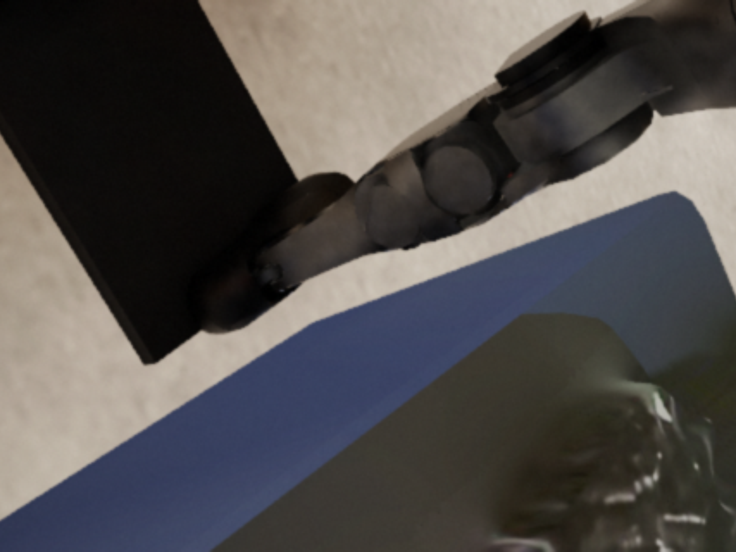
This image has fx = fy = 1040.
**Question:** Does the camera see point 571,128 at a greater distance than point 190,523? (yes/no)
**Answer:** yes

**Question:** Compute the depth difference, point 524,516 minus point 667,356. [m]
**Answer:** -0.108

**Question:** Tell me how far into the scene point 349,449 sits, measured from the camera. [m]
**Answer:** 0.609

